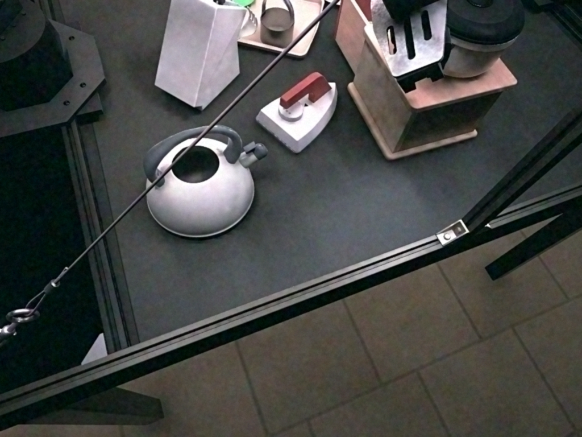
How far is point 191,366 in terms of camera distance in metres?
1.147

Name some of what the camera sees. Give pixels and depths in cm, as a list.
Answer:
- knife holder (208,30): 51.4 cm
- pot (478,62): 47.7 cm
- white utensil (246,30): 57.0 cm
- grey cylinder (270,35): 63.5 cm

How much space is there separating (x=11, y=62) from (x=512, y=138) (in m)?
0.677

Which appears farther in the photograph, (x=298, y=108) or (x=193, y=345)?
(x=298, y=108)

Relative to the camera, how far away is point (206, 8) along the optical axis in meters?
0.504

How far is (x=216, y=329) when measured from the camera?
17.24 inches

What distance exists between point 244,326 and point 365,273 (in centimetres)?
15.2

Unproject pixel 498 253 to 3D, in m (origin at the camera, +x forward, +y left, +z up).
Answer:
(1.382, -0.700, -0.118)

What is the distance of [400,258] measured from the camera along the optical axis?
49.2cm

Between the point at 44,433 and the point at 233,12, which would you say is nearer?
the point at 233,12

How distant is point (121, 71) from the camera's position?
24.20 inches

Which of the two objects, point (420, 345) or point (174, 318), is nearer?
point (174, 318)

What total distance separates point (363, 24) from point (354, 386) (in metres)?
0.951

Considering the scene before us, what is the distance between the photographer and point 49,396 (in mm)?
397

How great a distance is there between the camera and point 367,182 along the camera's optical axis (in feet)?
1.837

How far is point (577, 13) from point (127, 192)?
0.822 m

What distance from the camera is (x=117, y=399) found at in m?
0.737

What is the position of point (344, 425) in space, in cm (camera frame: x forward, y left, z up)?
(110.9, -14.4, -56.0)
